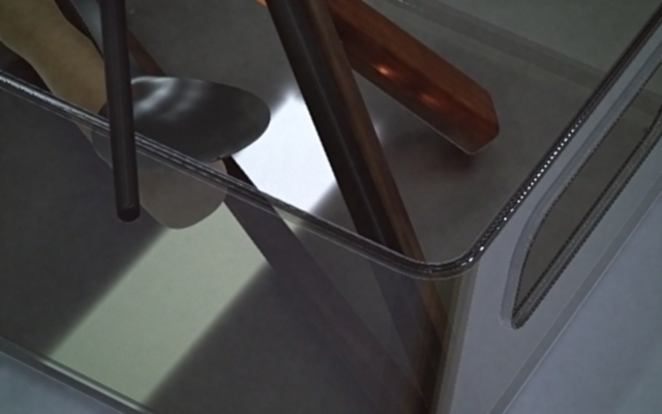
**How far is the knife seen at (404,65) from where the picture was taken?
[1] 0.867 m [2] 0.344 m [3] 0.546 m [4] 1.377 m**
3

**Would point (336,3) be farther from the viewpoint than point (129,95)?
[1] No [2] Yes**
2

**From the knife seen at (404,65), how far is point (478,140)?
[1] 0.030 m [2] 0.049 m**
1

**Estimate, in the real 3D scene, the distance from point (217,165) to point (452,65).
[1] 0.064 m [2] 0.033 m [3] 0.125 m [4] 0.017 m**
1

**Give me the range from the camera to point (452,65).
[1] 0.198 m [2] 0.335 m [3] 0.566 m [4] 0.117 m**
3

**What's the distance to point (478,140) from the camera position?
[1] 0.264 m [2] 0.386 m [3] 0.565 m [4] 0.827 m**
3

